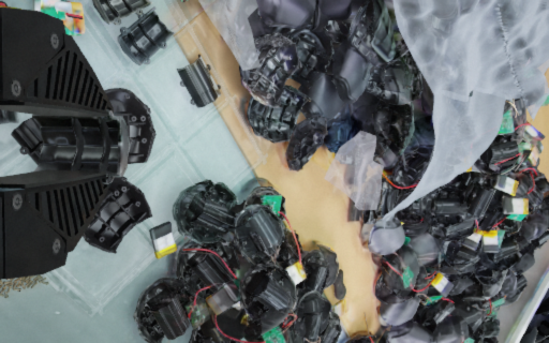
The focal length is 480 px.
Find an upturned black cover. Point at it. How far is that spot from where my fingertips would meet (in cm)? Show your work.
Where the fingertips would meet: pixel (81, 143), depth ≈ 20.1 cm
Upturned black cover: pixel (132, 43), depth ≈ 35.6 cm
Ahead = object depth − fingertip depth = 35.6 − 20.1 = 15.5 cm
Right of the fingertips ≈ -2.4 cm
Down from the fingertips ≈ -8.4 cm
Straight-line distance = √(ahead² + right² + down²) = √(15.5² + (-2.4)² + (-8.4)²) = 17.8 cm
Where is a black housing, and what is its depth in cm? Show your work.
Position in the image: (272, 61)
Edges: (254, 99), (285, 37)
Span in the image = √((285 − 254)² + (99 − 37)²) = 69 px
Actual span ≈ 6.0 cm
Depth = focal length × actual span ÷ span in the image = 480 × 6.0 ÷ 69 = 41.7 cm
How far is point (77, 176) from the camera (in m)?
0.174
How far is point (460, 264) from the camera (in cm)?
66.0
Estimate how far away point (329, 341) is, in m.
0.549
